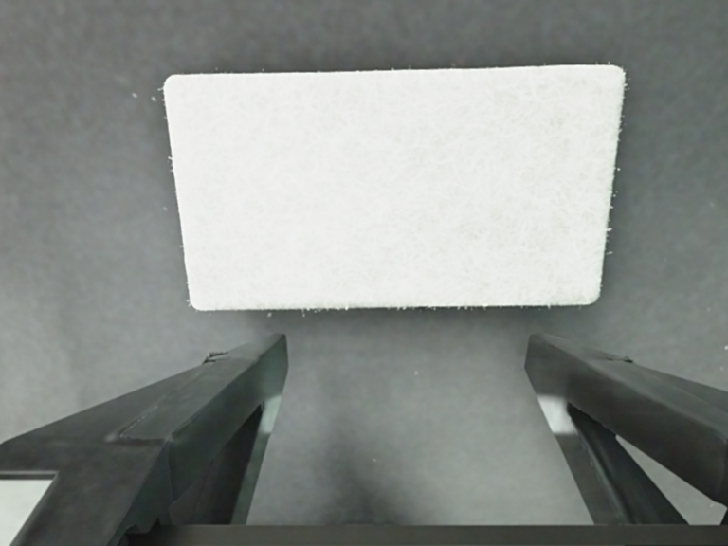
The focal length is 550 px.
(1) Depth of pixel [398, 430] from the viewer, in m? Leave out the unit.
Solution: 0.19
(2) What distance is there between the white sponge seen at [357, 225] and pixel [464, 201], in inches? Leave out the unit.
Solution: 1
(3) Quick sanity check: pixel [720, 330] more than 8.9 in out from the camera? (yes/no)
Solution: no
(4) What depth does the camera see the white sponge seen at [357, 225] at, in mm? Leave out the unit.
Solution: 134
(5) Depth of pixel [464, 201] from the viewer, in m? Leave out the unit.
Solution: 0.13
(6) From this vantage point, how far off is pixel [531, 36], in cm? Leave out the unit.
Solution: 15
